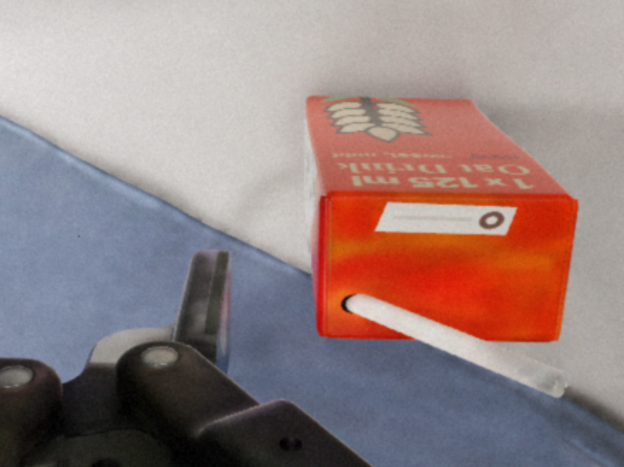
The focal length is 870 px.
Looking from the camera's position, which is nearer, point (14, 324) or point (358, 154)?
point (358, 154)

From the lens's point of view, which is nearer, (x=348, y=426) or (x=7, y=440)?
(x=7, y=440)

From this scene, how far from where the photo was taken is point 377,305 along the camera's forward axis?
168mm

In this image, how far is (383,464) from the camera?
29.0 centimetres

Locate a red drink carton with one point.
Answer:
(395, 220)

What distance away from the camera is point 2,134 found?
244 mm

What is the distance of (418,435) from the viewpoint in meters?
0.285

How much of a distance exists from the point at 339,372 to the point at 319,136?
0.326 ft

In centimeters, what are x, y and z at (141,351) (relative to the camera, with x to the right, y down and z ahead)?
(-2.3, 1.6, 11.5)

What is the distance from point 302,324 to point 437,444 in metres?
0.063

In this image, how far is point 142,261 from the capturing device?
10.16 inches

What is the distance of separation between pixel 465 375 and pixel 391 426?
1.20 inches

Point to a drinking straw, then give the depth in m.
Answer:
(465,344), 0.152 m

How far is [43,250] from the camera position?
255 mm

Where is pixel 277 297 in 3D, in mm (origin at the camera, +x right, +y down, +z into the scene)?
(-10, 20, 266)

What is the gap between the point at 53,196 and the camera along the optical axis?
24.9 cm

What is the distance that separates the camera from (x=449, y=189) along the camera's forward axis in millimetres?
168

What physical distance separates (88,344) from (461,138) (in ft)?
0.447

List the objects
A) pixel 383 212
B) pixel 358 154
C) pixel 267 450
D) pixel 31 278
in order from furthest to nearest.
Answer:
pixel 31 278 → pixel 358 154 → pixel 383 212 → pixel 267 450
